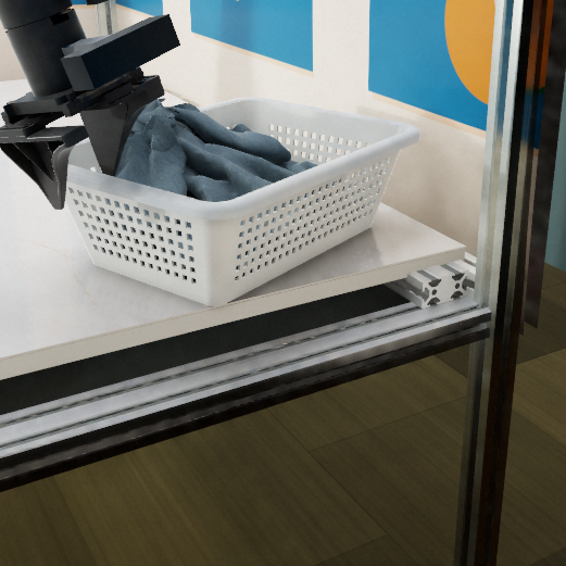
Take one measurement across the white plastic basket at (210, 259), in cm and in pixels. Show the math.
Physical size ≈ 33.0 cm
Edges: (82, 240), (397, 156)
Size in the image = √((397 − 82)² + (240 − 156)²) = 326 px
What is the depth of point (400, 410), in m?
2.022
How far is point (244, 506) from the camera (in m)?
1.699
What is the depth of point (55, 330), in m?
0.722
